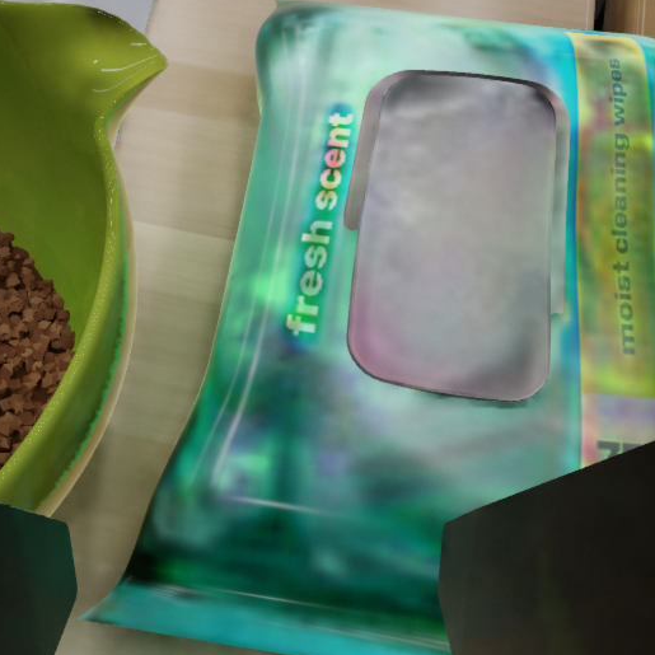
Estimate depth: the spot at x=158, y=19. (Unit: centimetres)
roughly 31.2 cm
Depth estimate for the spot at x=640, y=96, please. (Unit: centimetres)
roughly 24.7 cm
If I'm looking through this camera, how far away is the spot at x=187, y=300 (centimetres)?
roughly 25.5 cm
